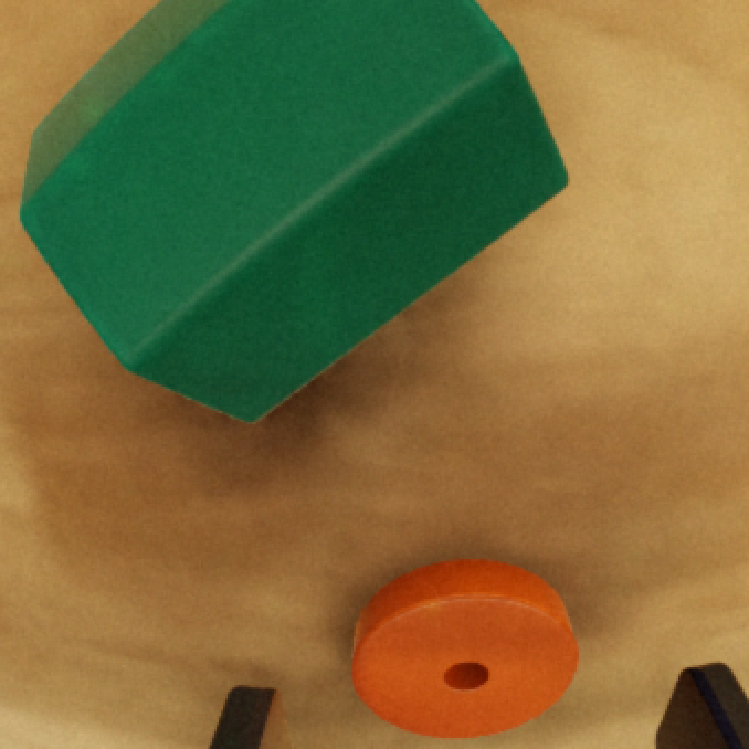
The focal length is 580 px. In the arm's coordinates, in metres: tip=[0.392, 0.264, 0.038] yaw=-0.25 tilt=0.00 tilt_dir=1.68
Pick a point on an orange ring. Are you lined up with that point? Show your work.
Orange ring: pixel (473, 668)
Spot straight below the gripper: (473, 639)
Gap right in the picture ~ 0.000 m
Gap up in the picture ~ -0.002 m
Picture right, in the arm's axes = (cos(yaw), sin(yaw)) = (cos(-0.25), sin(-0.25)) = (0.969, -0.247)
Picture up, in the arm's axes = (-sin(yaw), cos(yaw)) = (0.247, 0.969)
Move = gap right * picture right + gap up * picture up = 0.000 * (0.969, -0.247) + (-0.002) * (0.247, 0.969) = (0.000, -0.002) m
New position = tip + move = (0.392, 0.264) + (0.000, -0.002) = (0.392, 0.262) m
Distance to move = sqrt(0.000**2 + (-0.002)**2) = 0.002 m
Lined up (within 0.02 m)? 0.002 < 0.02, so yes
